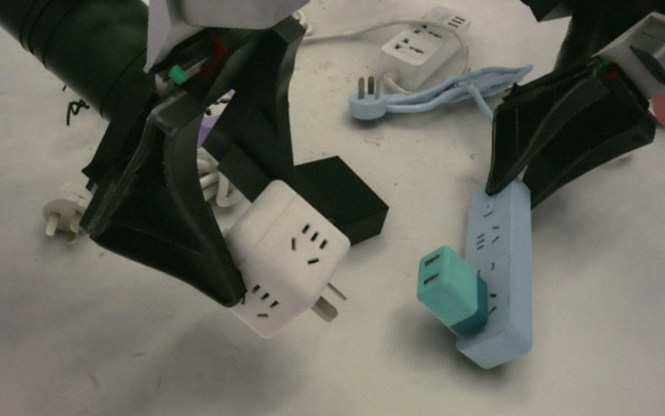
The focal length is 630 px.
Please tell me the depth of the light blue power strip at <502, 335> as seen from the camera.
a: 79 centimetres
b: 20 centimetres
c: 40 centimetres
c
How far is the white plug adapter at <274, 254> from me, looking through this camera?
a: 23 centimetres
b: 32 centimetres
b
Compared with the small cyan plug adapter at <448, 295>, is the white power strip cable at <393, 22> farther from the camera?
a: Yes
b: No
a
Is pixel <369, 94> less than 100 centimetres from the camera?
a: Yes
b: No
a
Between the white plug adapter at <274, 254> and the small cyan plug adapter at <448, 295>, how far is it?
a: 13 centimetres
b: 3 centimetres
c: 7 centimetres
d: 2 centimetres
a
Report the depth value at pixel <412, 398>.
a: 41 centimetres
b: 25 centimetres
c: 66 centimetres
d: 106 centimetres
a
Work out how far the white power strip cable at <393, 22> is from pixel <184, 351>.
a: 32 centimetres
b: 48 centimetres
b
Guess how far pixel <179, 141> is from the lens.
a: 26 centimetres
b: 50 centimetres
a
